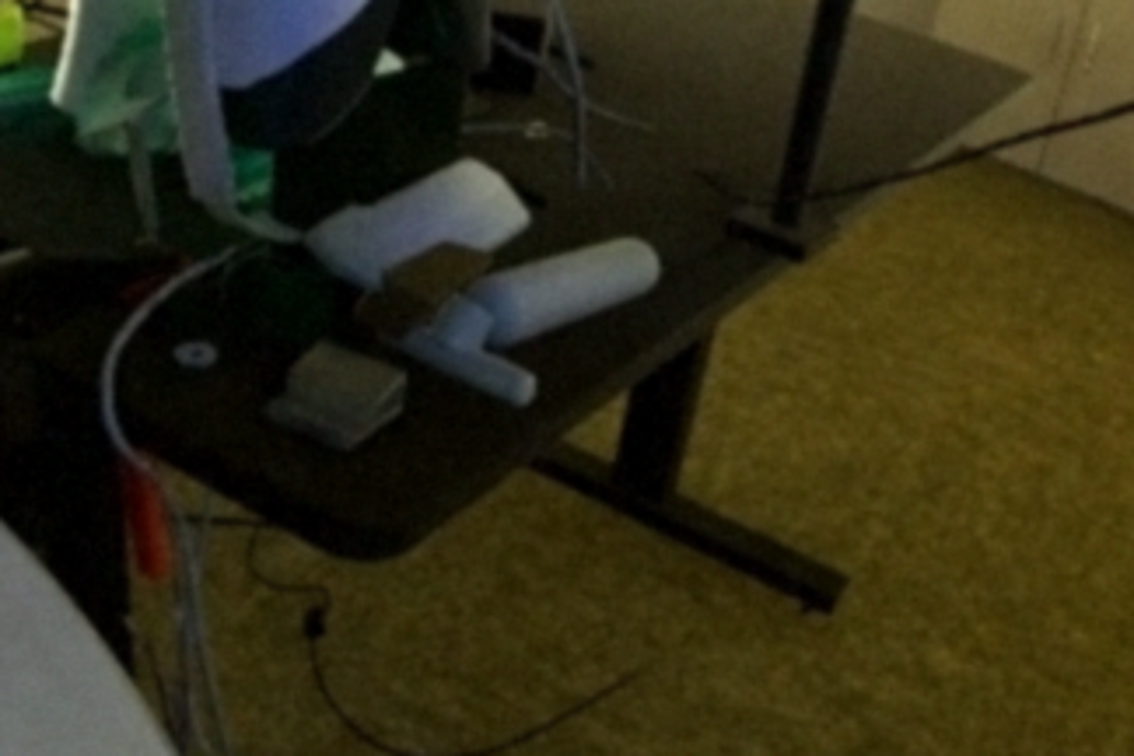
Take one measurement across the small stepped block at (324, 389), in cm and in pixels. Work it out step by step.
Actual size ~ 4.8 cm
Edges: (287, 374), (391, 418)
Apparent size = sqrt((391 - 287)**2 + (418 - 374)**2) = 113 px
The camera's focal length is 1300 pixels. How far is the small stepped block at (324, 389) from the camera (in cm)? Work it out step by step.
Depth = focal length * actual size / apparent size = 1300 * 4.8 / 113 = 55.2 cm
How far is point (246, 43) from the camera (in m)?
0.485
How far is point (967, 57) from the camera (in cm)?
128.0
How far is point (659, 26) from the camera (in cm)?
116.2
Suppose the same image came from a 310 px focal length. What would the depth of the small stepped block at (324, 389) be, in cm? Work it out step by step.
Depth = focal length * actual size / apparent size = 310 * 4.8 / 113 = 13.2 cm
